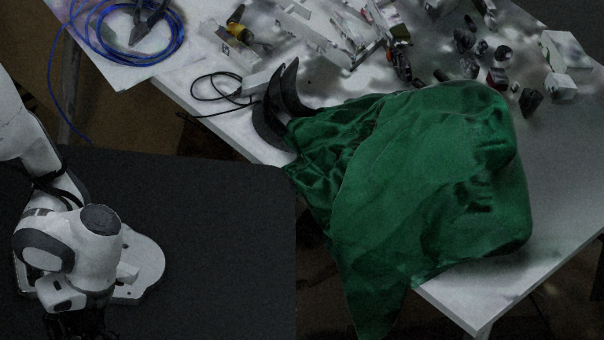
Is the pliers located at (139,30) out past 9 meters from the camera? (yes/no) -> no
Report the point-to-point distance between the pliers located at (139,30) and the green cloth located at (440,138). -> roughly 0.76 meters
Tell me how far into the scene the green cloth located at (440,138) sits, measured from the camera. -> roughly 4.26 meters
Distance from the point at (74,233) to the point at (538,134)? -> roughly 1.37 meters
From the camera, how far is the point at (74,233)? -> roughly 3.59 meters
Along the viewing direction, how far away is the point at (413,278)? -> roughly 4.30 meters
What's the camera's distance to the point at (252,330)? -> roughly 4.12 meters
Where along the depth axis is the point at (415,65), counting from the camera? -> roughly 4.72 meters
